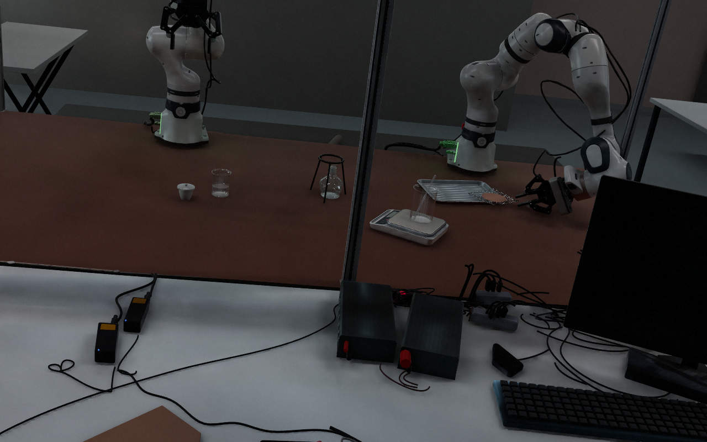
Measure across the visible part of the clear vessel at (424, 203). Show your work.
True size: about 11.9 cm
Opposite edges: (422, 224), (426, 184)
Apparent size = sqrt((426 - 422)^2 + (224 - 184)^2) = 40 px
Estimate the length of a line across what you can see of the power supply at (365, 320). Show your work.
True size: about 12.1 cm
Opposite edges: (338, 320), (394, 322)
Apparent size = sqrt((394 - 338)^2 + (322 - 320)^2) = 56 px
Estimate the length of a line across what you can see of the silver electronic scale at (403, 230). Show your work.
True size: about 20.0 cm
Opposite edges: (378, 215), (442, 234)
Apparent size = sqrt((442 - 378)^2 + (234 - 215)^2) = 67 px
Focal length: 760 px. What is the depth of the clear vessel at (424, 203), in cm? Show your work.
Depth = focal length * true size / apparent size = 760 * 11.9 / 40 = 226.1 cm
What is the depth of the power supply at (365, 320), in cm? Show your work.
Depth = focal length * true size / apparent size = 760 * 12.1 / 56 = 164.2 cm
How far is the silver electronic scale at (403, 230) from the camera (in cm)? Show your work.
Depth = focal length * true size / apparent size = 760 * 20.0 / 67 = 226.9 cm
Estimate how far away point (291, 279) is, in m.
1.859
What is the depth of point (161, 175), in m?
2.393
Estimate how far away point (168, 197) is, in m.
2.239
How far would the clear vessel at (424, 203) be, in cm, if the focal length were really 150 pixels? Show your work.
Depth = focal length * true size / apparent size = 150 * 11.9 / 40 = 44.6 cm
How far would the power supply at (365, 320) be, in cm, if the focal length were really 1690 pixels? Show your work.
Depth = focal length * true size / apparent size = 1690 * 12.1 / 56 = 365.2 cm
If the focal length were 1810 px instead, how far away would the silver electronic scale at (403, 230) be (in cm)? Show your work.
Depth = focal length * true size / apparent size = 1810 * 20.0 / 67 = 540.3 cm
